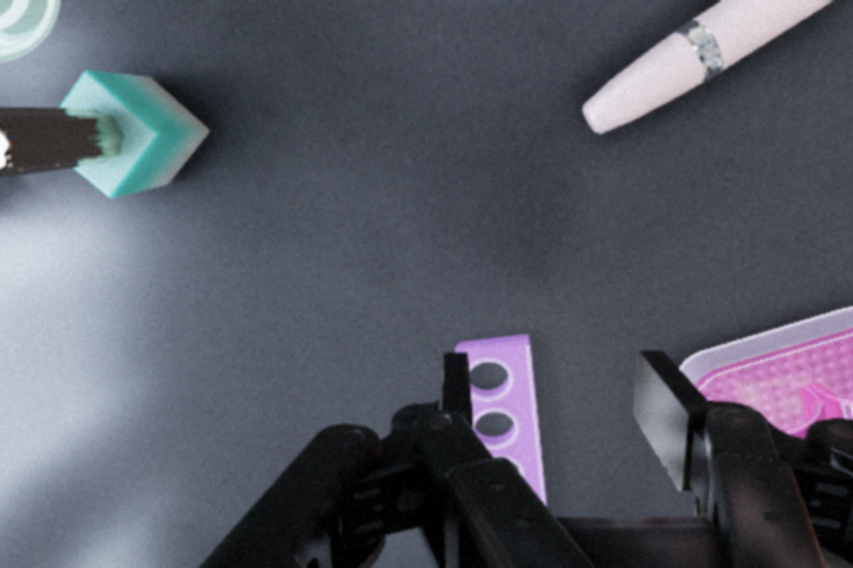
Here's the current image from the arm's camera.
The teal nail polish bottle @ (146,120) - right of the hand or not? Nope
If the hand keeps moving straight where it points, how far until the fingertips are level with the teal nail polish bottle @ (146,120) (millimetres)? Approximately 17 millimetres
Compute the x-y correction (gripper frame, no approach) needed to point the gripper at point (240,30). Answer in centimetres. 10.0 centimetres left / 10.1 centimetres up
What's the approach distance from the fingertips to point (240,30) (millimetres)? Approximately 54 millimetres
